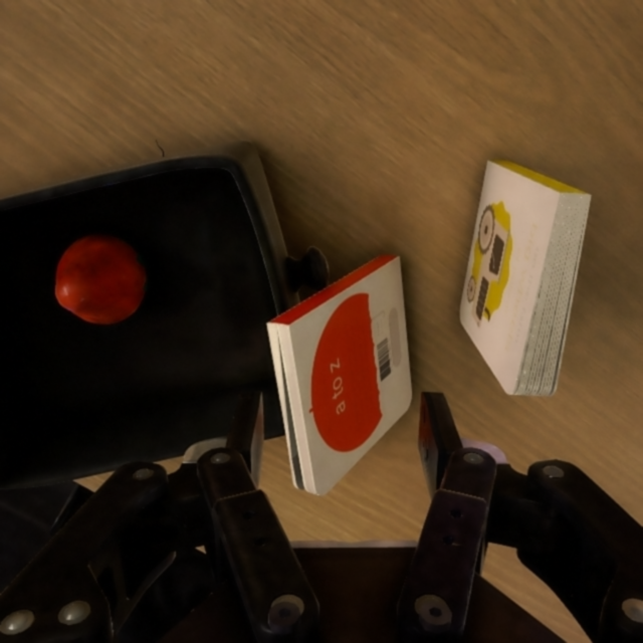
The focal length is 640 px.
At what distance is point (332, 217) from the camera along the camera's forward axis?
34.2 cm

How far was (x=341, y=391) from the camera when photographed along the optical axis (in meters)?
0.308

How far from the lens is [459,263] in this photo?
354 mm

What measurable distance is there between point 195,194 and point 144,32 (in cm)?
7.9

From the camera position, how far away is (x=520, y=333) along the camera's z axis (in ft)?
0.877

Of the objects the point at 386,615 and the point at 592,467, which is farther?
the point at 592,467

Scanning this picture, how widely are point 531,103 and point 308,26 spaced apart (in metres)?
0.118

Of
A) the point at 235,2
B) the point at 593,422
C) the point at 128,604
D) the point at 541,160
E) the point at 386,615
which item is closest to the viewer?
the point at 386,615

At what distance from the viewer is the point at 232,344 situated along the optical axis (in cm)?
35.9

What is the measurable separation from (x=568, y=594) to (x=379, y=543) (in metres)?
0.049

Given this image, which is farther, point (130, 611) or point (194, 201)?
point (194, 201)

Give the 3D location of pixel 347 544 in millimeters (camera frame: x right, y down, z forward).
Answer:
(6, 49, 141)

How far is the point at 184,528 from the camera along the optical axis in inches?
6.35

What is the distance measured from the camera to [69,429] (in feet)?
1.204

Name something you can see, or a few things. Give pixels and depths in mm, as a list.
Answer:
- red white book (316, 377): 290 mm
- red strawberry toy (114, 271): 308 mm

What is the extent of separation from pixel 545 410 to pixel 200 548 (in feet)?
0.774

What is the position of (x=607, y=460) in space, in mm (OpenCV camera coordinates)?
(180, 87, 403)

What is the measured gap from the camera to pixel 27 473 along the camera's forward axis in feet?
1.071
